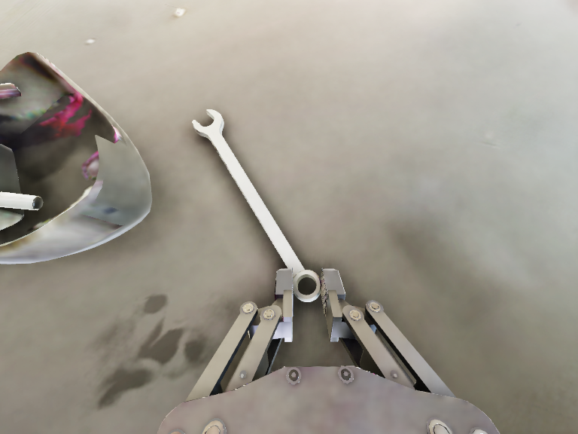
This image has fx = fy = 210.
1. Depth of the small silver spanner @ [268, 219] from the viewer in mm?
130mm
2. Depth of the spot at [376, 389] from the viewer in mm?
63mm
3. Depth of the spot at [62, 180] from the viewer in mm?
117mm
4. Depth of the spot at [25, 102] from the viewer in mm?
114mm
